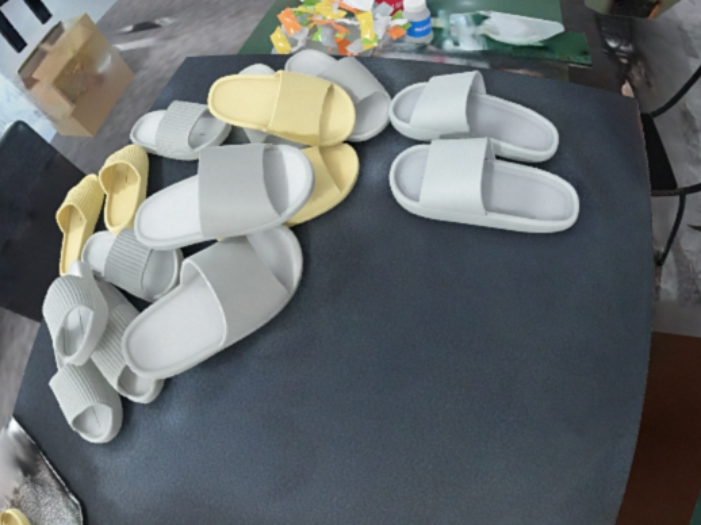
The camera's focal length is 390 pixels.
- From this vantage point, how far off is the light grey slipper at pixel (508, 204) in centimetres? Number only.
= 46.0
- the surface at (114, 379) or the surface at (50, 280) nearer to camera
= surface at (114, 379)
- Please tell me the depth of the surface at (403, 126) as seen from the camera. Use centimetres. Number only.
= 53.1
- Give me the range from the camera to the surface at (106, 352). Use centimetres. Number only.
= 46.5
